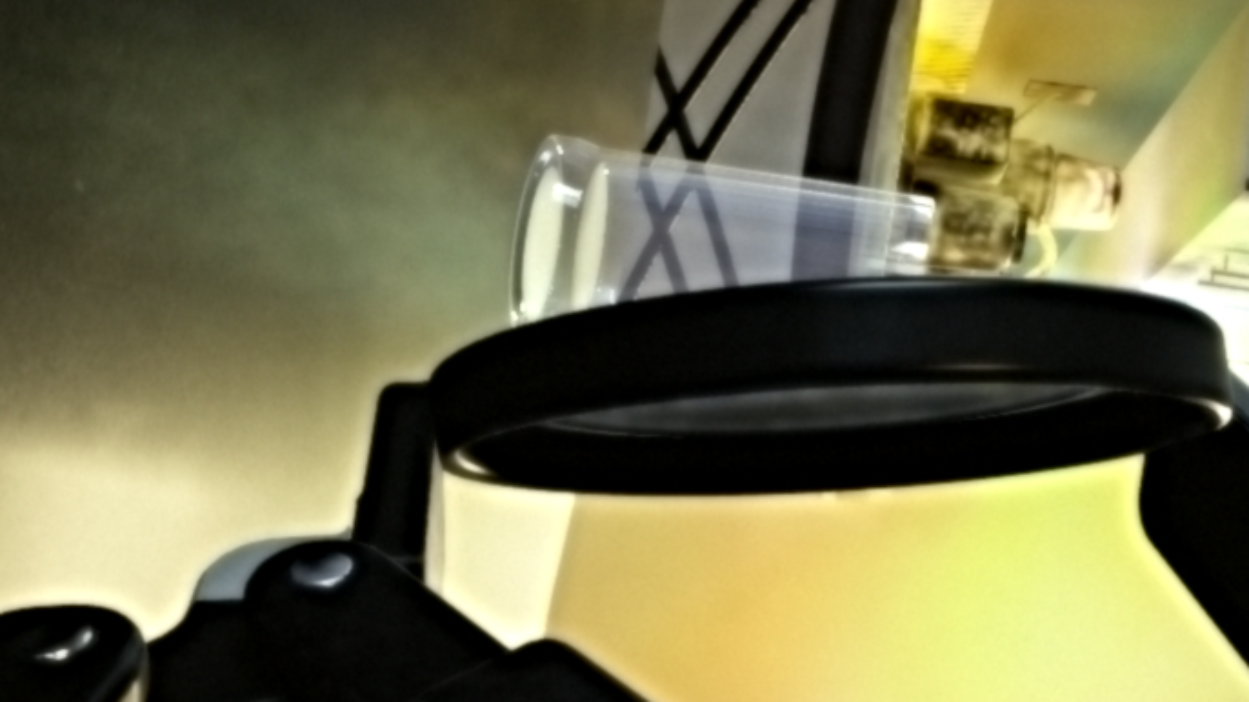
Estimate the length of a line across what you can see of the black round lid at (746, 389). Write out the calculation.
True span ≈ 7.2 cm
Edge pixels: (431, 407), (1228, 363)
Apparent span = sqrt((1228 - 431)^2 + (407 - 363)^2) = 798 px
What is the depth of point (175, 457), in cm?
30.3
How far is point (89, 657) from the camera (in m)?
0.104
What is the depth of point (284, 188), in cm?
33.8
